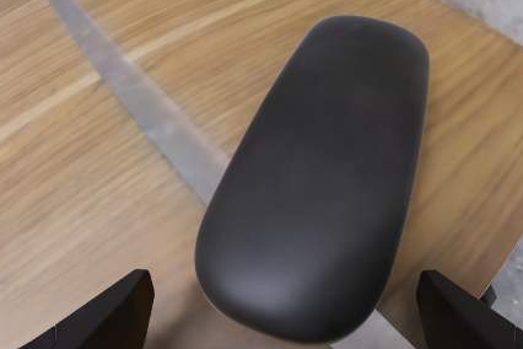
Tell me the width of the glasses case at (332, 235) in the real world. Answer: 6.0 centimetres
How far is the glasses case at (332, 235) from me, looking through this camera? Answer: 10.4 centimetres
